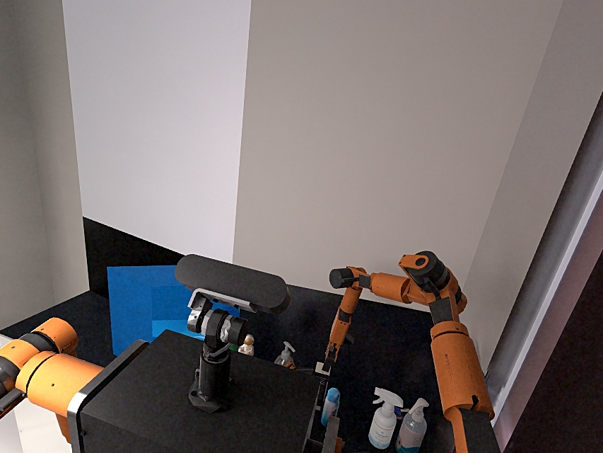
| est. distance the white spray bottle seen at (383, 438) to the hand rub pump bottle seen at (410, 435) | 3.2 inches |
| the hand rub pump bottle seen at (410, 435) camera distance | 39.5 inches |
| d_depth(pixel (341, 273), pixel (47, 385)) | 15.6 inches |
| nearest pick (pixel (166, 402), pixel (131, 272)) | pixel (166, 402) |
